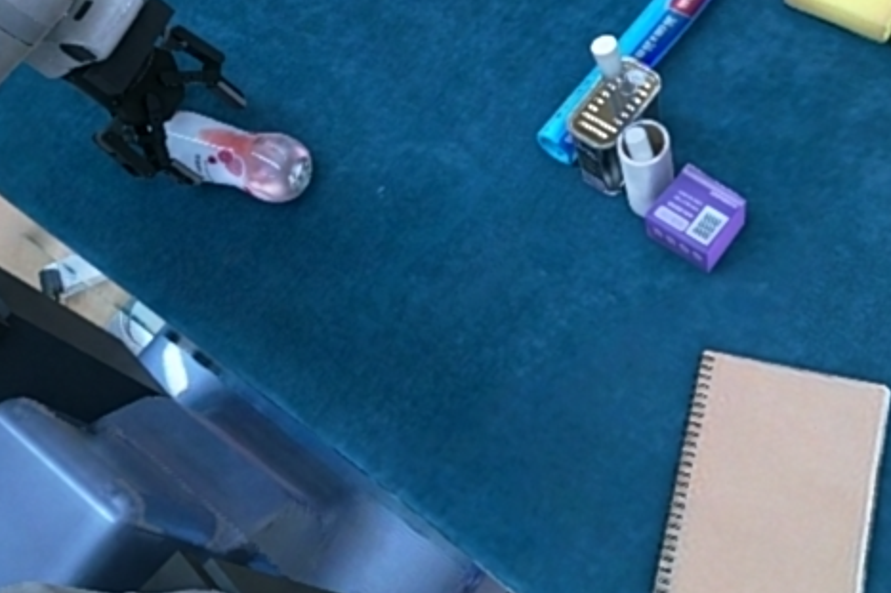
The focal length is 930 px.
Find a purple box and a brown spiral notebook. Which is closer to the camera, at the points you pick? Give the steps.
Purple box: pixel (710, 216), depth ≈ 83.5 cm
Brown spiral notebook: pixel (760, 552), depth ≈ 73.4 cm
Depths: 73.4 < 83.5
Closer to the camera: brown spiral notebook
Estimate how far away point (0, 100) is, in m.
1.098
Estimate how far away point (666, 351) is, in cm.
83.2
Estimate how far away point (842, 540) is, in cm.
72.8
